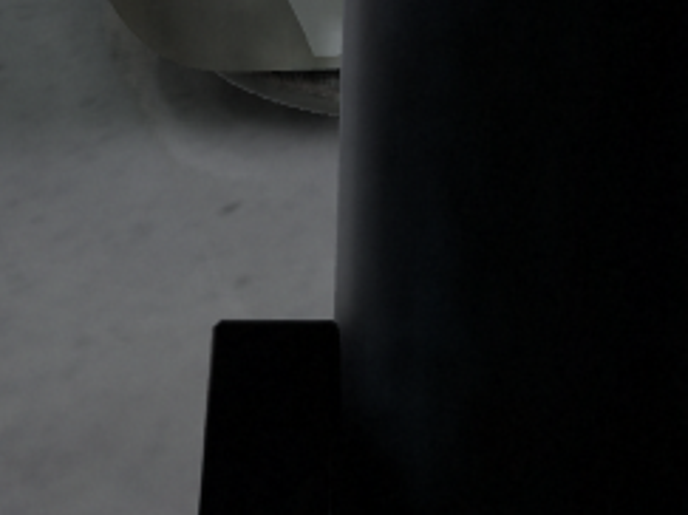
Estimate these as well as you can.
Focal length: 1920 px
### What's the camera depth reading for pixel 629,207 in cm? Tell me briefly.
Pixel 629,207 is at a depth of 8.8 centimetres.

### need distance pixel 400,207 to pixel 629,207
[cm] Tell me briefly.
distance from pixel 400,207 to pixel 629,207 is roughly 1.1 centimetres

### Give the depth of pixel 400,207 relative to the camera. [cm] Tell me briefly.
The camera sees pixel 400,207 at a depth of 9.0 centimetres.

